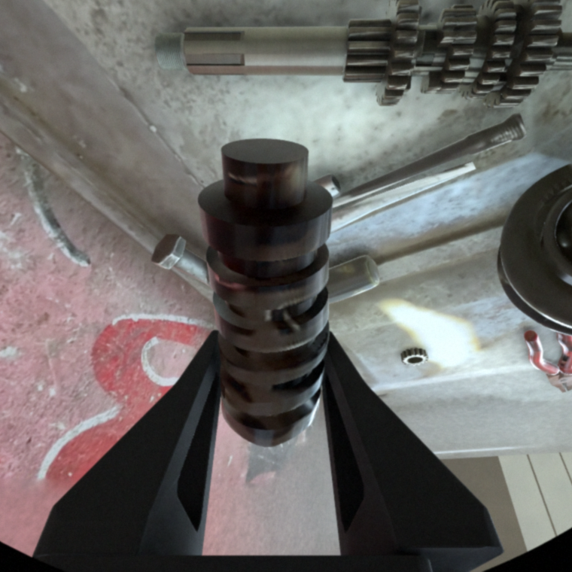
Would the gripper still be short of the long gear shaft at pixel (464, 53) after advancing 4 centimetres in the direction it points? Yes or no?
yes
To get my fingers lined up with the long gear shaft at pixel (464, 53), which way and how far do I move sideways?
8.8 centimetres to the right
